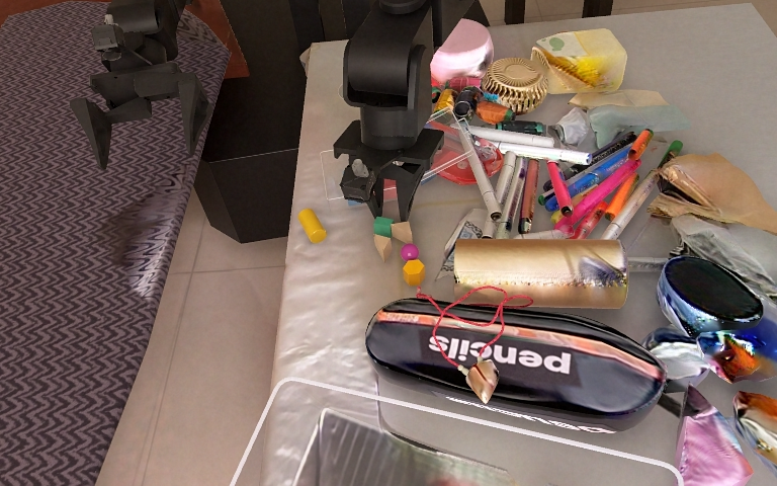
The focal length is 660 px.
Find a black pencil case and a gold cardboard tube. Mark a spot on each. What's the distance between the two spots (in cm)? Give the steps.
Black pencil case: at (584, 393), depth ≈ 52.4 cm
Gold cardboard tube: at (573, 260), depth ≈ 60.0 cm
Offset in the image plane ≈ 10.4 cm
Depth offset = 60.0 − 52.4 = 7.6 cm
Straight-line distance = √(offset in the image plane² + depth offset²) = √(10.4² + 7.6²) = 12.9 cm
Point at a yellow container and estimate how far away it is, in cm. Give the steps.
Position in the image: (589, 59)
Edges: (577, 31), (582, 92)
Size in pixels = √((582 − 577)² + (92 − 31)²) = 61 px
True size ≈ 7.7 cm
Distance from the camera = focal length × true size ÷ size in pixels = 660 × 7.7 ÷ 61 = 83.3 cm
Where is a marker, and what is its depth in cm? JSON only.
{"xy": [590, 203], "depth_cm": 70.9}
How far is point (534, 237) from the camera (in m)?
0.686
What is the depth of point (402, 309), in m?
0.598
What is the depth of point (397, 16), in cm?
62.5
